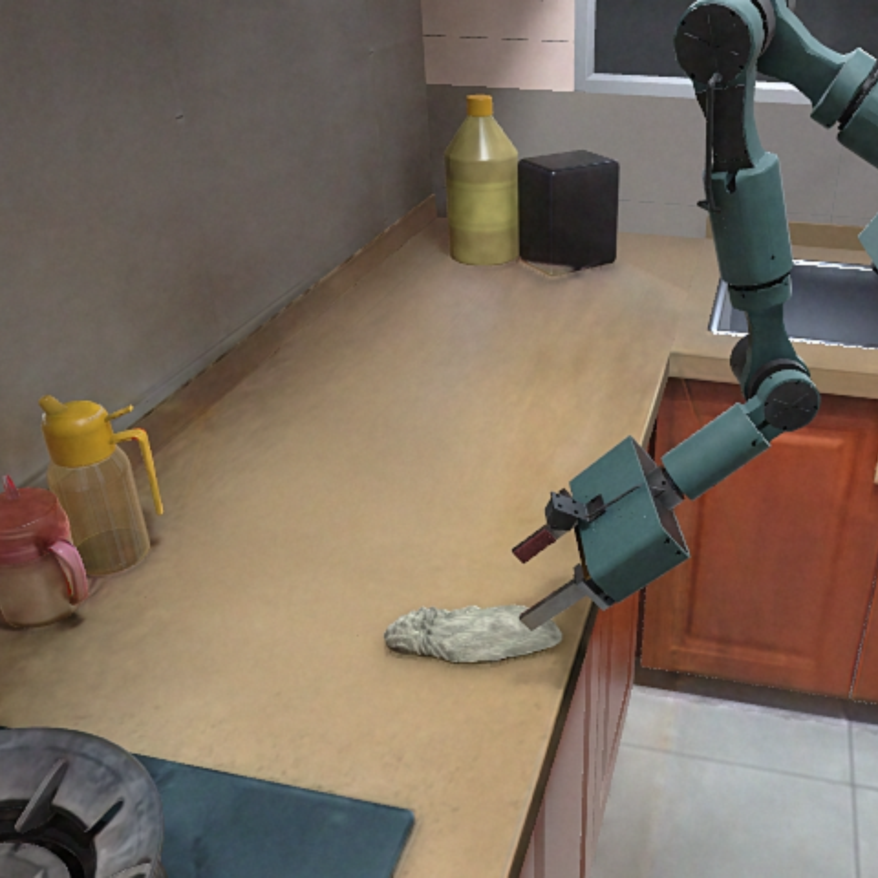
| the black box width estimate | 0.2 meters |
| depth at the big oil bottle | 1.7 meters |
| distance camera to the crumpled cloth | 0.9 meters |
